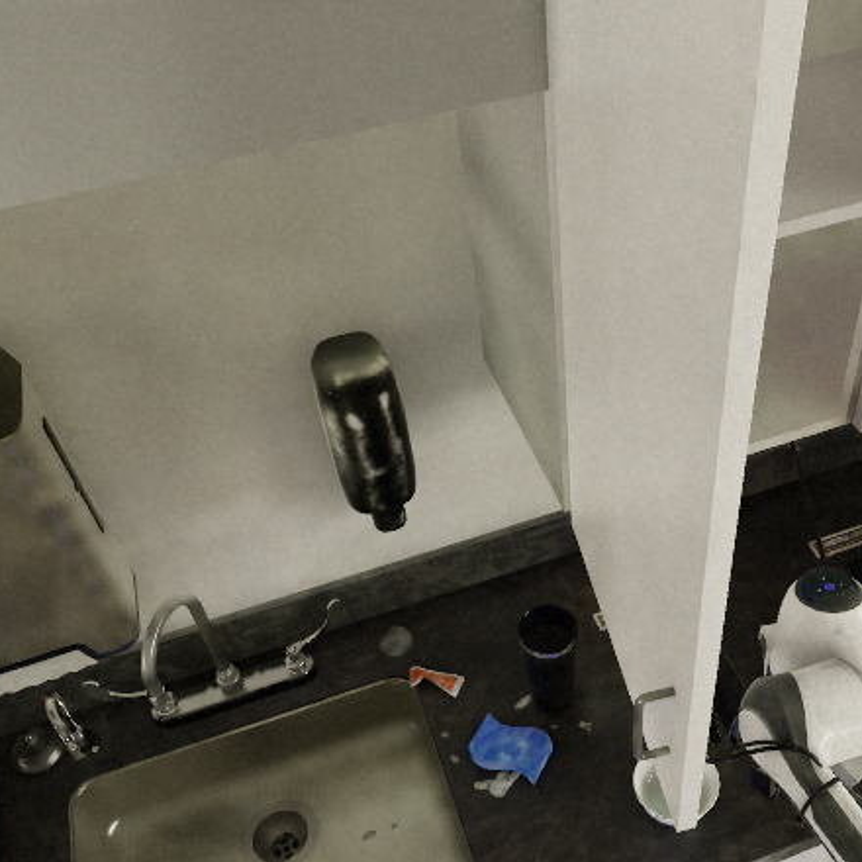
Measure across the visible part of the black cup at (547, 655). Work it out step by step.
Actual size ≈ 7.5 cm
Endpoints: (523, 655), (575, 655)
Apparent size = 575 - 523 = 52 px
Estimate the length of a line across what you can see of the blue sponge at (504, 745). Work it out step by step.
Actual size ≈ 11.5 cm
Endpoints: (474, 735), (546, 760)
Apparent size = √((546 - 474)² + (760 - 735)²) = 76 px
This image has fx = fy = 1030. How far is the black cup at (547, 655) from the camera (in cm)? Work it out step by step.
Distance = focal length · actual size / apparent size = 1030 · 7.5 / 52 = 148.6 cm
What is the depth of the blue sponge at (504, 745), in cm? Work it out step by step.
Distance = focal length · actual size / apparent size = 1030 · 11.5 / 76 = 155.9 cm
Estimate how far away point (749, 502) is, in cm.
184.9
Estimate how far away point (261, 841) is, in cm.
163.0
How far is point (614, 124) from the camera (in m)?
0.671
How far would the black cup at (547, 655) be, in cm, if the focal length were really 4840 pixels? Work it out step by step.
Distance = focal length · actual size / apparent size = 4840 · 7.5 / 52 = 698.1 cm
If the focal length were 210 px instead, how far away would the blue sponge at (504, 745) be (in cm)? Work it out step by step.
Distance = focal length · actual size / apparent size = 210 · 11.5 / 76 = 31.8 cm
